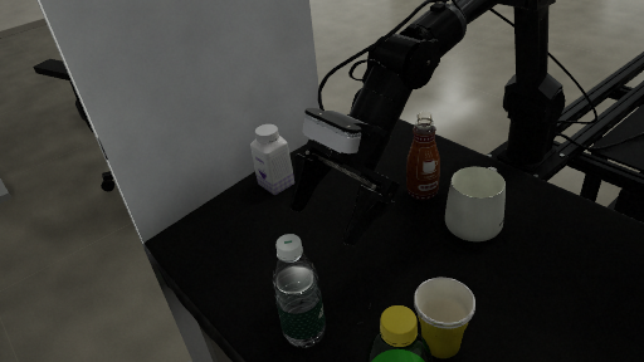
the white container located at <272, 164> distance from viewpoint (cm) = 93
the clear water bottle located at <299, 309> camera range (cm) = 63
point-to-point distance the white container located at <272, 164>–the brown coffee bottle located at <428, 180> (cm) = 28
